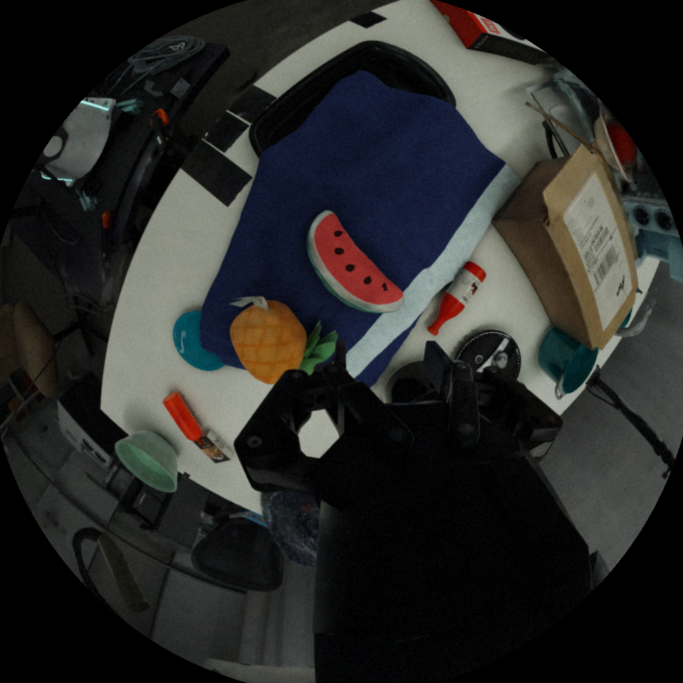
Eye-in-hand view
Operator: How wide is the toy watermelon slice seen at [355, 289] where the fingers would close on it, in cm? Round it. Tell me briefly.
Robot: Around 5 centimetres, I'd say.
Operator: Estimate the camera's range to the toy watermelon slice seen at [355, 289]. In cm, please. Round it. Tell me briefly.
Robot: Approximately 25 centimetres.
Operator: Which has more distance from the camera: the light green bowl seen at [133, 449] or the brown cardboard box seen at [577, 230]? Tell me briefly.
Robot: Farther: the light green bowl
